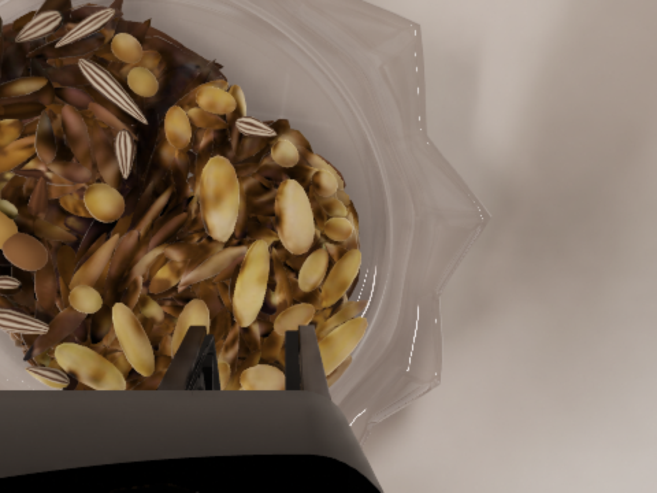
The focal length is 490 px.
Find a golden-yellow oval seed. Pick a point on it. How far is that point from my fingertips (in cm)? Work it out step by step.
Where the fingertips would meet: at (252, 363), depth ≈ 11.9 cm
Golden-yellow oval seed: at (218, 181), depth ≈ 14.2 cm
Ahead = object depth − fingertip depth = 14.2 − 11.9 = 2.3 cm
Right of the fingertips ≈ -1.2 cm
Down from the fingertips ≈ -4.8 cm
Straight-line distance = √(ahead² + right² + down²) = √(2.3² + (-1.2)² + (-4.8)²) = 5.5 cm
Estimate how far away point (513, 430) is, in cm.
19.9
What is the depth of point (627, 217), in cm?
17.2
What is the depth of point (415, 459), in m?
0.204
